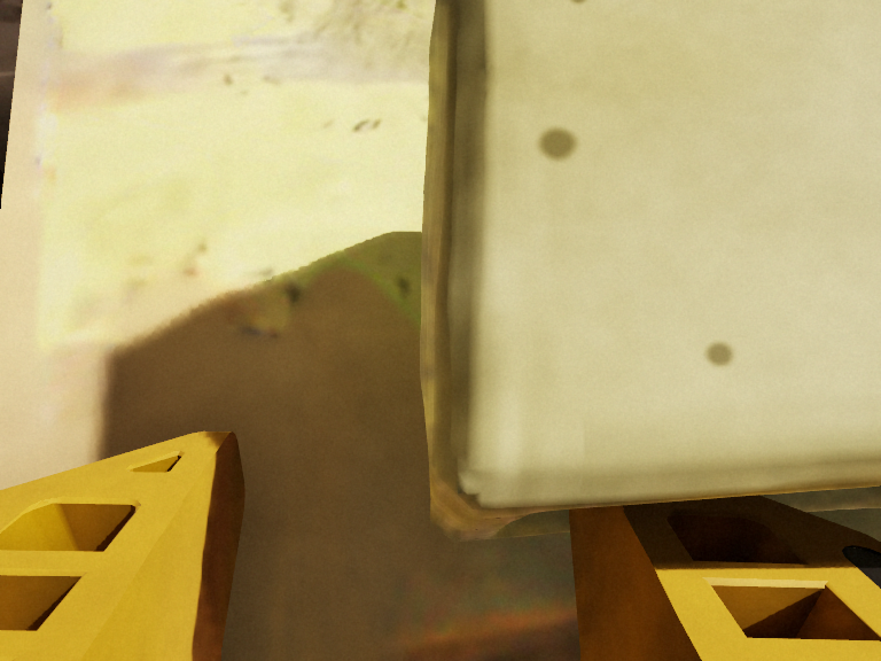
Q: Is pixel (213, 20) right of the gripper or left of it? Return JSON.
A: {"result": "left"}
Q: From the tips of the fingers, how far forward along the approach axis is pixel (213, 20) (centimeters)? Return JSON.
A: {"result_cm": 11.5}
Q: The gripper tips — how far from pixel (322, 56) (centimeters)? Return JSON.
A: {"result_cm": 11.2}
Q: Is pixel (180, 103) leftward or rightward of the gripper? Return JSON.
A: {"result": "left"}
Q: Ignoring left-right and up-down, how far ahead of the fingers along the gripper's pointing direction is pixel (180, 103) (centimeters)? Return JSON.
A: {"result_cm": 9.0}
